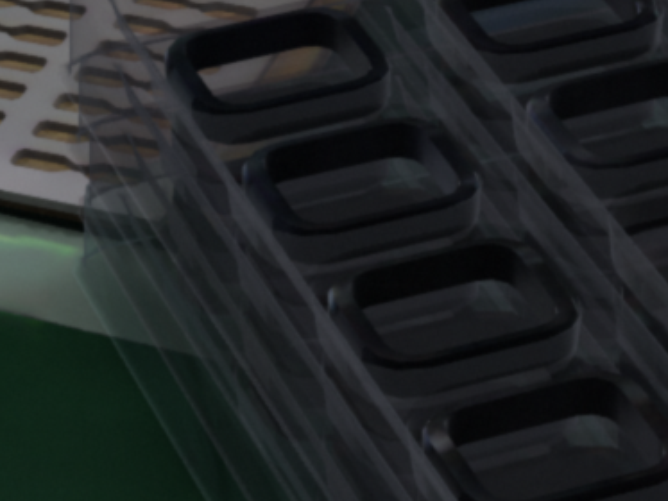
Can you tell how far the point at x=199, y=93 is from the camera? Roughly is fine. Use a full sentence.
The camera sees the point at x=199, y=93 at a depth of 36 inches.
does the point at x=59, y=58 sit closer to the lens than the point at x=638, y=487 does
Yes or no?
No
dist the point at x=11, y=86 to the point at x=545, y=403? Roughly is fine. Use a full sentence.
Measured in 3D, the distance from the point at x=11, y=86 to the point at x=545, y=403 is 11 inches.
